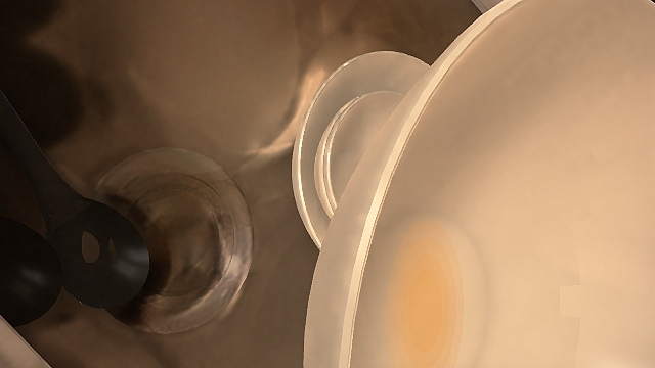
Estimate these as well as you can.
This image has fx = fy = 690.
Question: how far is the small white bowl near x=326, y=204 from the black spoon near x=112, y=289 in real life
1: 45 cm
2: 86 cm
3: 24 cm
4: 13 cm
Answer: 4

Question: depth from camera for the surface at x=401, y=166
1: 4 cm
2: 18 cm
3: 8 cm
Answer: 2

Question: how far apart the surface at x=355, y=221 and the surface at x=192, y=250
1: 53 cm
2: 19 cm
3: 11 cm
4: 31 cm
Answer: 4

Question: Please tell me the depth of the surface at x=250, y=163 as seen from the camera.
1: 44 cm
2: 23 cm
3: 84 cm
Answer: 1

